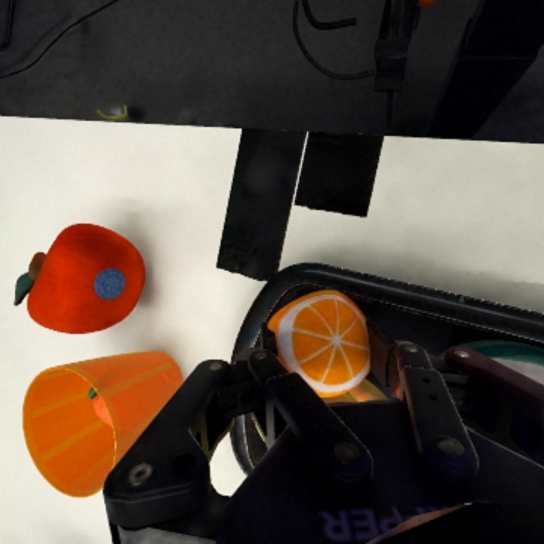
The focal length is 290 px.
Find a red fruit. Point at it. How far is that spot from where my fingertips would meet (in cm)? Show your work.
Where the fingertips would meet: at (315, 333), depth ~ 17.1 cm
Red fruit: at (74, 268), depth ~ 18.3 cm
Ahead = object depth - fingertip depth = 18.3 - 17.1 = 1.2 cm
Right of the fingertips ~ -15.0 cm
Down from the fingertips ~ -3.8 cm
Straight-line distance = sqrt(ahead**2 + right**2 + down**2) = sqrt(1.2**2 + (-15.0)**2 + (-3.8)**2) = 15.5 cm
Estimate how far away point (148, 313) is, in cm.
24.9
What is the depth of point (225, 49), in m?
1.066
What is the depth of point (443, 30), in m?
0.838
